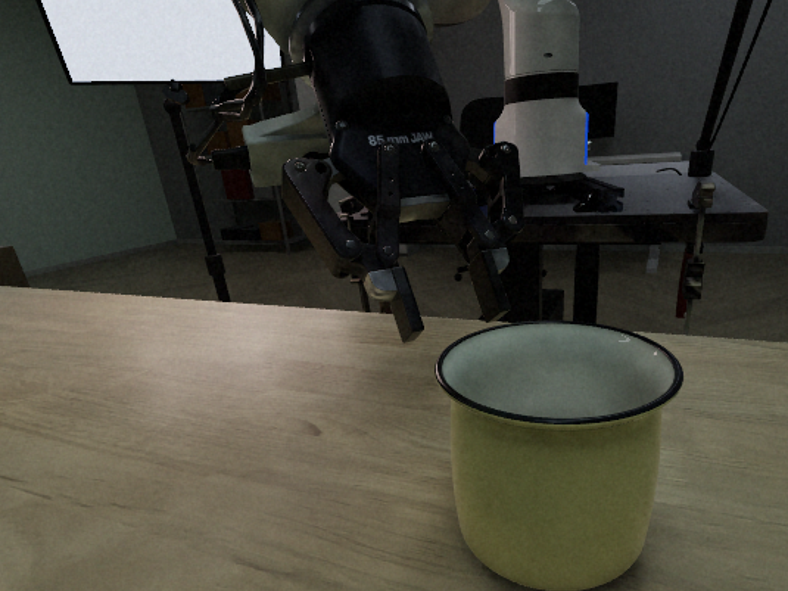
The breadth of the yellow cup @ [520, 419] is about 3.1 in.
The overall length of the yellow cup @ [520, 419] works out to 4.7 in.
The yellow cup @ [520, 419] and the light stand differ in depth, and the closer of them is the yellow cup.
